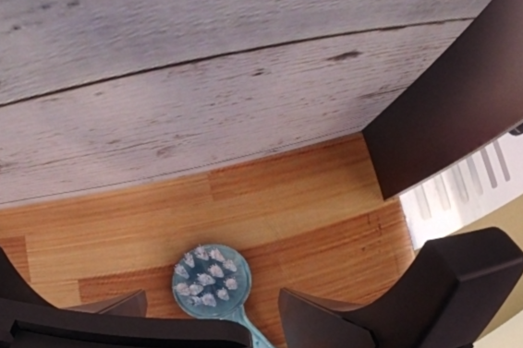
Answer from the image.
How far should the hand move laterally to line up with the spot at <405, 263> in inches? No need to be exact.
=> 5 to the right
How far should the hand move laterally to line up with the spot at <375, 284> in inches? No need to be exact.
=> 4 to the right
If the hand keeps moving straight where it points, how far until the fingertips are level with the spot at <405, 263> in inches? No need to be exact. Number only.
=> 1
